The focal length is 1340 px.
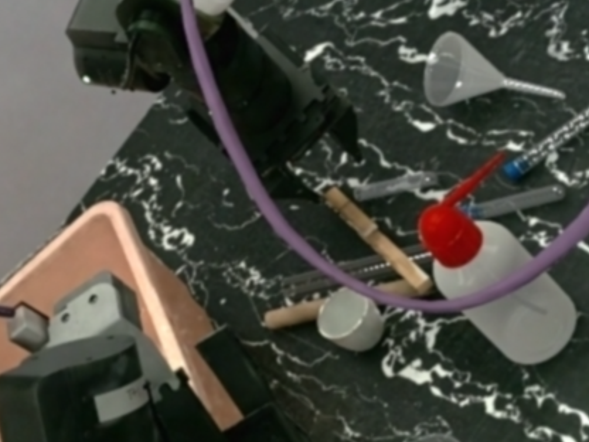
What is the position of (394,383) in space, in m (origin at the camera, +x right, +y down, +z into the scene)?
(0.074, 0.121, 0.995)

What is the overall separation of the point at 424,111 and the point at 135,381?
0.575 meters

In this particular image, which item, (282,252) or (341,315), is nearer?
(341,315)

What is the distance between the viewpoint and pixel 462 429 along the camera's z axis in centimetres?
93.4

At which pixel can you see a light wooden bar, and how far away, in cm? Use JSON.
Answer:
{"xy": [390, 252], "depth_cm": 103.3}

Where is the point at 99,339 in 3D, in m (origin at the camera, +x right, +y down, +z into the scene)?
(-0.095, 0.058, 0.652)

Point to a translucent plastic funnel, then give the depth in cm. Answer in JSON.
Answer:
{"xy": [448, 70], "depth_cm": 108.0}

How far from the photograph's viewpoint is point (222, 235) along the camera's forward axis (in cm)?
121.3

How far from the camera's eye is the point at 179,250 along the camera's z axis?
48.85 inches

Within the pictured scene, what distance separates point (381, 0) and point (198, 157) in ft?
0.747

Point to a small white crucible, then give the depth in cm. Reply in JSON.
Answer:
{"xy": [346, 313], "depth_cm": 104.0}

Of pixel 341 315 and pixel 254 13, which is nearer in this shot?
pixel 341 315

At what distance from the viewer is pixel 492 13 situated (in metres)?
1.159

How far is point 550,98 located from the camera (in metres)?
1.062

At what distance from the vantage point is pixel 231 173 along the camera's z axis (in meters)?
1.256

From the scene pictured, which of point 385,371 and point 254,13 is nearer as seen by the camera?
point 385,371

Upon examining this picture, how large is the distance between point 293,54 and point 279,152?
85mm

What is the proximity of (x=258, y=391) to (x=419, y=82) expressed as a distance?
49.9 cm

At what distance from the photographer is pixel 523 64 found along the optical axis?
3.613 ft

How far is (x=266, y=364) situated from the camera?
3.567 ft
